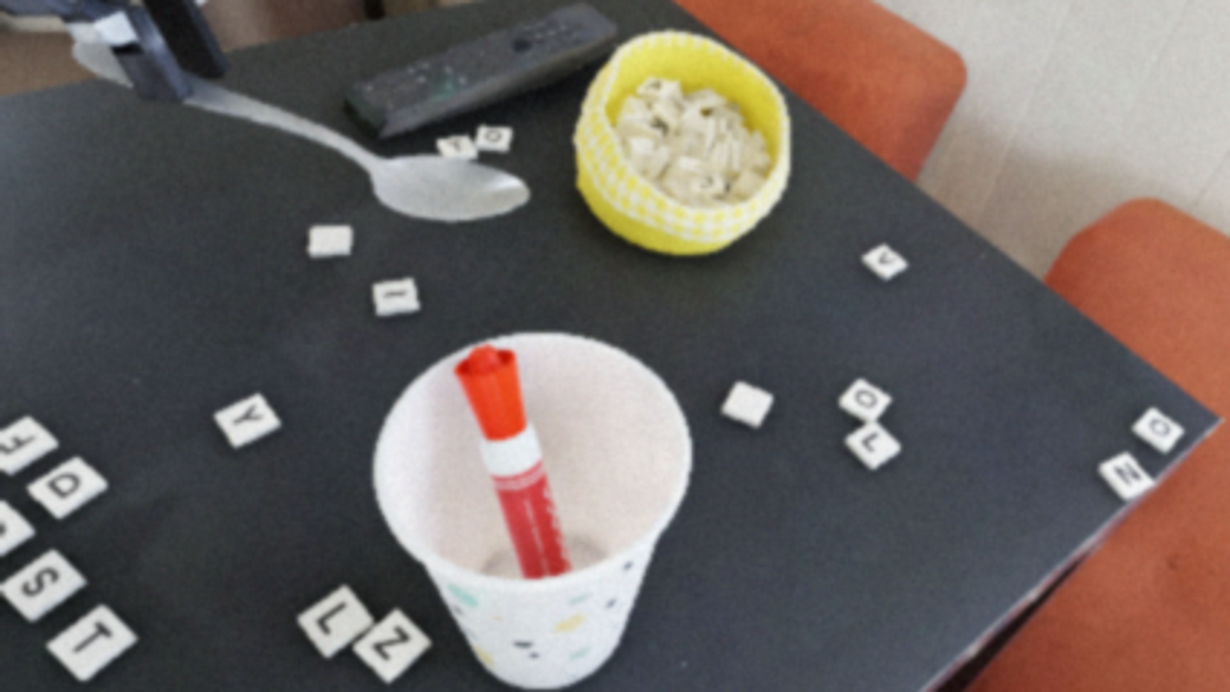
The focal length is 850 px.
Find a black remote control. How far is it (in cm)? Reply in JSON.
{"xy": [496, 73], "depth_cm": 53.2}
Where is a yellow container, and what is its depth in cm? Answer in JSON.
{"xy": [681, 224], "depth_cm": 44.5}
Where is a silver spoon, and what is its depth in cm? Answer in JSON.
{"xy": [429, 189], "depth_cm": 35.9}
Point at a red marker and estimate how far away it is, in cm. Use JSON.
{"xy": [519, 482], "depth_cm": 26.9}
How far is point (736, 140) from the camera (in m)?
0.521
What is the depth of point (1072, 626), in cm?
68.0
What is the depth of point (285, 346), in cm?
39.6
